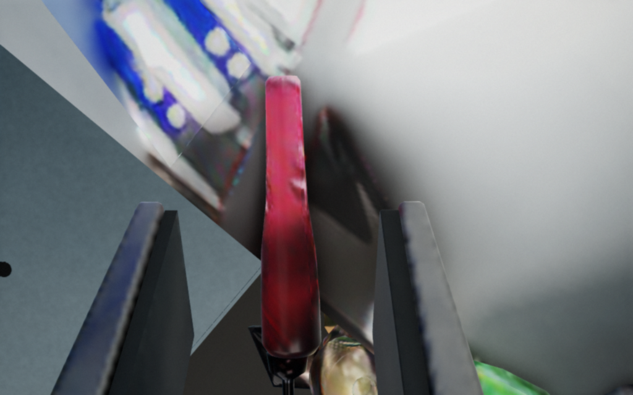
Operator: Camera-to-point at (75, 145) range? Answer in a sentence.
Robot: The depth is 540 mm.
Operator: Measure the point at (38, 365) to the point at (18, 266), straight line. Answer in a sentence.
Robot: That's roughly 83 mm.
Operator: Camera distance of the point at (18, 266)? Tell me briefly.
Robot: About 557 mm.
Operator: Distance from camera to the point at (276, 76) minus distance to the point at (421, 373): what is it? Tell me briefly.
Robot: 59 mm more distance.
